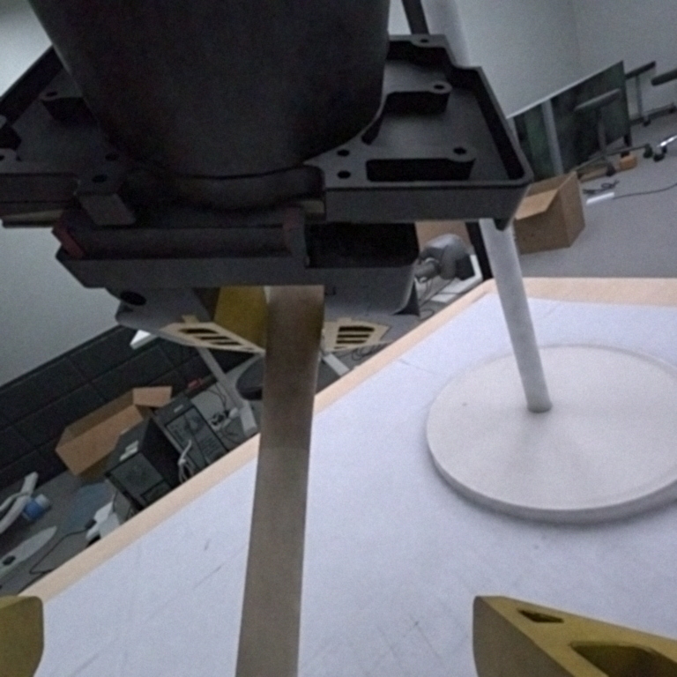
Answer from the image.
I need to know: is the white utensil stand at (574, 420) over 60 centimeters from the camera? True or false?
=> false
